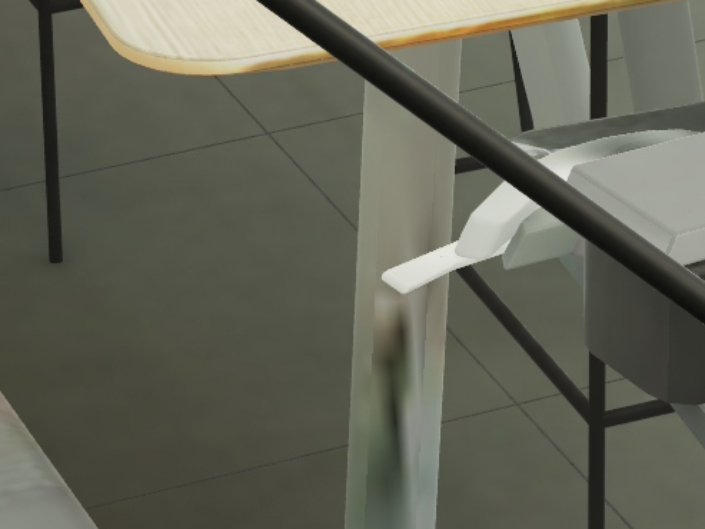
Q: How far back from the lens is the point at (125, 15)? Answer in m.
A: 2.14 metres
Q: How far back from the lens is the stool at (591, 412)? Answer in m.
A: 3.38 metres
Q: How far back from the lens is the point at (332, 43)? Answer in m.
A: 1.77 metres
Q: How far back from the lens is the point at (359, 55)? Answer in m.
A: 1.77 metres
